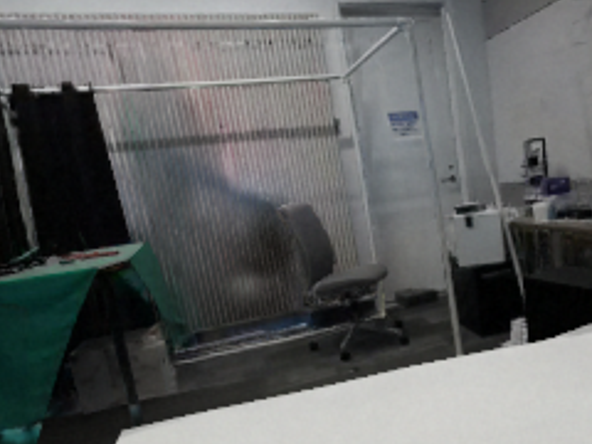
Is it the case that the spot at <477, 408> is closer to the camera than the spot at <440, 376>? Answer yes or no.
Yes

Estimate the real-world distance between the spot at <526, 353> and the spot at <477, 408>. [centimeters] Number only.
13.6

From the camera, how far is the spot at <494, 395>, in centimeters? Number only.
47.3

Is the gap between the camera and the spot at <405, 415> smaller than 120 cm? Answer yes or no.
Yes

